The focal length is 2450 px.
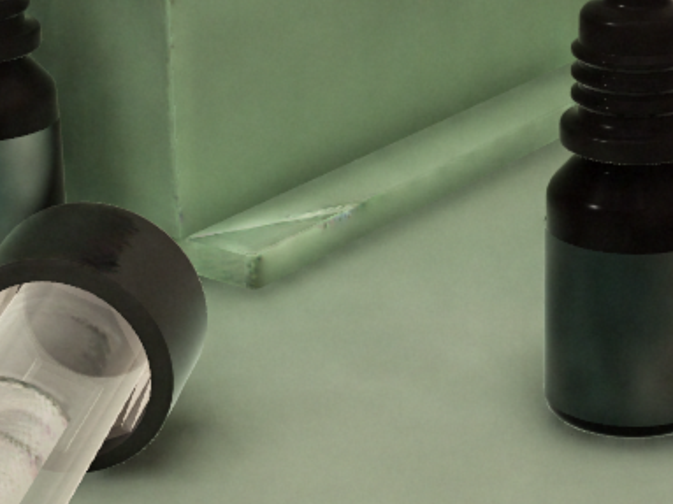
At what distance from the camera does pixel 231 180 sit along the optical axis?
1.284 ft

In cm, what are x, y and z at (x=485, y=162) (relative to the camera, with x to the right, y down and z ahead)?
(2.6, -1.5, 42.5)

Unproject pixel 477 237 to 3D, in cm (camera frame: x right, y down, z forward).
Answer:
(2.3, -0.2, 39.9)

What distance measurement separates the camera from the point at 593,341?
1.060 feet

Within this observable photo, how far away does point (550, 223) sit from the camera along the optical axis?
0.325 metres

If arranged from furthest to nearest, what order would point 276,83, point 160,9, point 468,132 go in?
1. point 468,132
2. point 276,83
3. point 160,9

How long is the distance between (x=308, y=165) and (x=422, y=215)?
0.021 meters

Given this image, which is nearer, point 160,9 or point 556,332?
point 556,332

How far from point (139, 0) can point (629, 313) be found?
0.098m

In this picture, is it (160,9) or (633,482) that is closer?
(633,482)

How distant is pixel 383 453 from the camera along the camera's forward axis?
0.326 m

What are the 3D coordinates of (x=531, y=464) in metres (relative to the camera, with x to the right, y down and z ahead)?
(0.026, 0.028, 0.322)

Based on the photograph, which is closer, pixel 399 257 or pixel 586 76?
pixel 586 76

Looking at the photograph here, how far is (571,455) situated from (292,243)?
0.251 feet

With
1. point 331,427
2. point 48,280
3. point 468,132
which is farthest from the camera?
point 468,132

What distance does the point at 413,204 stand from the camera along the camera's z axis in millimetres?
410

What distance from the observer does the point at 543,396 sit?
0.342m

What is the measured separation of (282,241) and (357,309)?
1.9 centimetres

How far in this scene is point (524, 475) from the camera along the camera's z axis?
0.319m

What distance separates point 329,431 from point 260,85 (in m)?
0.079

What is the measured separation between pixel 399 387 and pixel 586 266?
39 millimetres

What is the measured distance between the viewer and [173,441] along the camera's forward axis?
13.04 inches

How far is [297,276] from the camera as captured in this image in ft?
1.265
